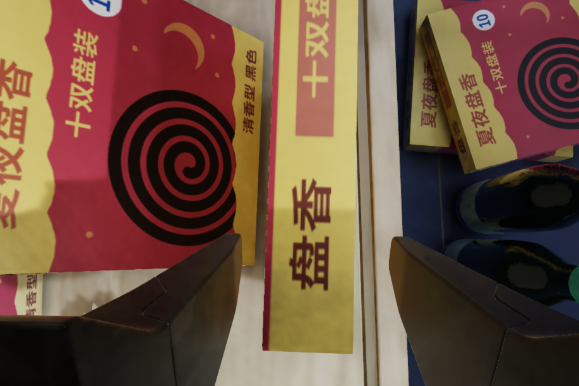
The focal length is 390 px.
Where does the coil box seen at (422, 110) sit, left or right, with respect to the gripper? Right
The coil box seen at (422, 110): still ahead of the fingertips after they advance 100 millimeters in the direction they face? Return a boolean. True
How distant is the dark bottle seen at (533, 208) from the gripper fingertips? 181 millimeters
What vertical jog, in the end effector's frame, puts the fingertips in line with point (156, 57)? Up by 51 millimeters
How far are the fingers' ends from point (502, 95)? 264 millimeters
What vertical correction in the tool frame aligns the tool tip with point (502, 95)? Up by 20 millimeters
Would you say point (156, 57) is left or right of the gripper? Left
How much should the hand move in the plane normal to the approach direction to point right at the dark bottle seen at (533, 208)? Right by 136 millimeters; down by 34 millimeters
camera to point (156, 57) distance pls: 179 millimeters
